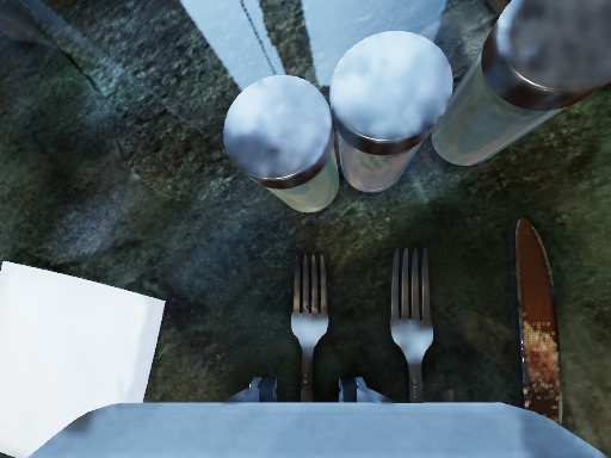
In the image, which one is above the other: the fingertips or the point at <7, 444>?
the fingertips

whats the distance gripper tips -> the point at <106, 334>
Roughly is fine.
0.16 meters

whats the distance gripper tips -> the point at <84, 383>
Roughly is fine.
0.18 meters

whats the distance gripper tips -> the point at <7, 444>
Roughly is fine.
0.25 meters

